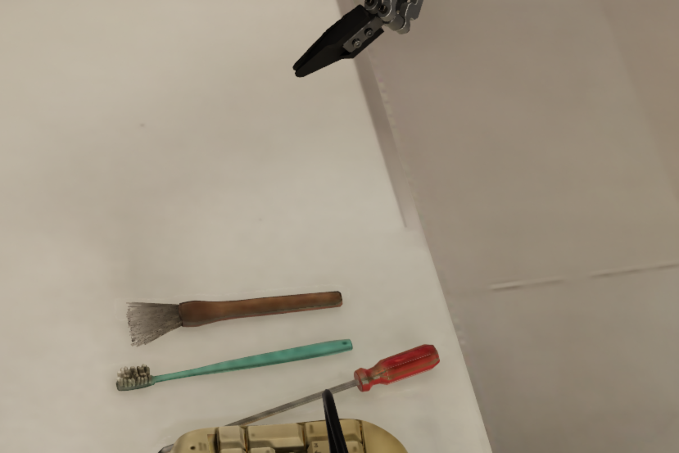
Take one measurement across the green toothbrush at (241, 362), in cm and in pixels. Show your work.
Real size ≈ 16.3 cm
Edge pixels: (117, 380), (352, 346)
Size in the image = √((352 − 117)² + (380 − 346)²) = 237 px
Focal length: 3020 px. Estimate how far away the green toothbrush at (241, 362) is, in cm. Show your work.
Depth = focal length × real size ÷ size in the image = 3020 × 16.3 ÷ 237 = 207.7 cm
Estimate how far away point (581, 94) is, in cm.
300.9
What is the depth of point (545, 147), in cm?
295.7
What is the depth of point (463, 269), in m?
2.84
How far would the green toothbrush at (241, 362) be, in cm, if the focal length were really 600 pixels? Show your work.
Depth = focal length × real size ÷ size in the image = 600 × 16.3 ÷ 237 = 41.3 cm
